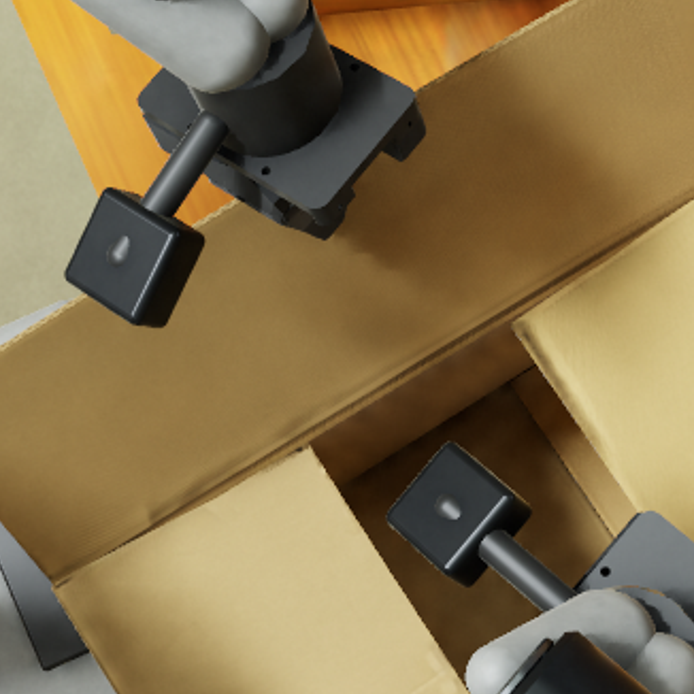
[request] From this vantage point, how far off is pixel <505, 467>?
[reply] About 1187 mm
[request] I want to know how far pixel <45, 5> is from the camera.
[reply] About 1260 mm
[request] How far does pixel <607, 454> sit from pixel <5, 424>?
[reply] About 296 mm
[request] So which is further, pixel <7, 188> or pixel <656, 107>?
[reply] Pixel <7, 188>
